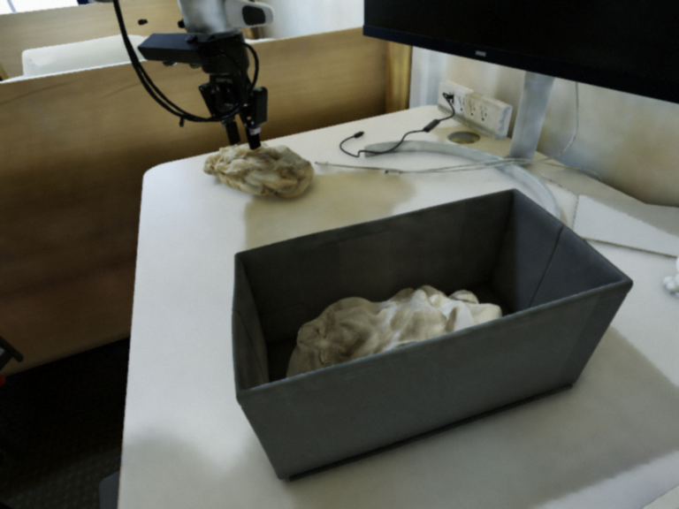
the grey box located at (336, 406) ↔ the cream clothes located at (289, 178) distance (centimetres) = 44.4
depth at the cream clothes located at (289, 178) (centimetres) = 62.3
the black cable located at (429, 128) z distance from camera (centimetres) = 75.2
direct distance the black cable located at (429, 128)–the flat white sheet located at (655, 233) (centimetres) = 41.8
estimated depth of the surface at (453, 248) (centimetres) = 39.7
